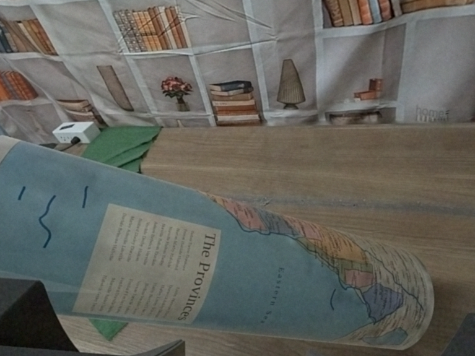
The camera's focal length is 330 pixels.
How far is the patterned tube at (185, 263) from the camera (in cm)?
26.8
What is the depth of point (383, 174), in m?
0.69
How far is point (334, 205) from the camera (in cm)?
66.2
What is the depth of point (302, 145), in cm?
82.0
